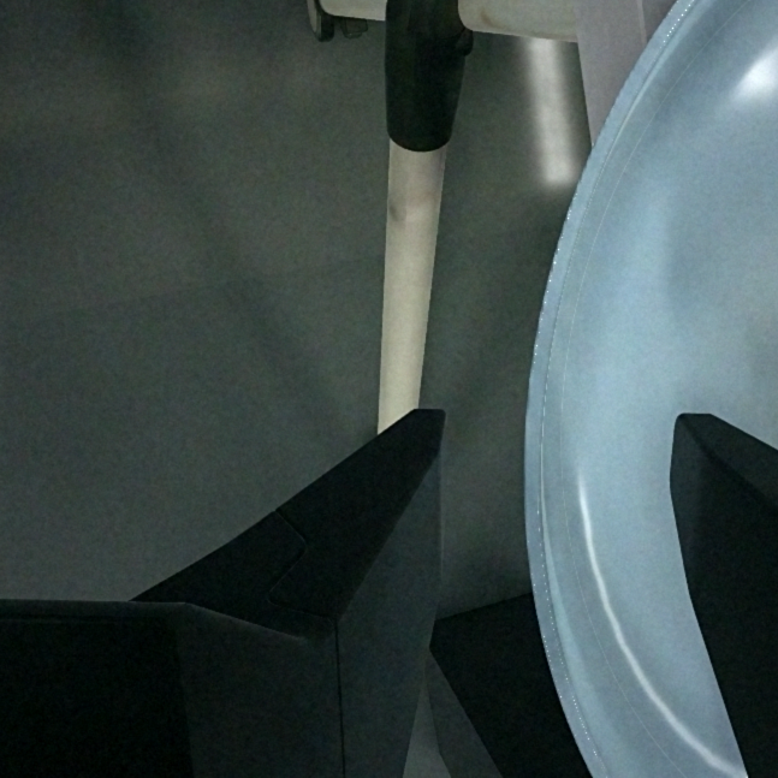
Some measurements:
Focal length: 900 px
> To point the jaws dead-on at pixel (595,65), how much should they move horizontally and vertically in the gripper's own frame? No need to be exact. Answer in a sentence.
Before approaching pixel (595,65), the arm must first move 0.01 m to the right and 0.04 m up.
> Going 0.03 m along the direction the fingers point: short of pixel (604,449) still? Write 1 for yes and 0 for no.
0
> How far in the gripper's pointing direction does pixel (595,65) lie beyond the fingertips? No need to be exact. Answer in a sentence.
Looking down the gripper's axis, the fingertips are behind pixel (595,65) by 0.06 m.
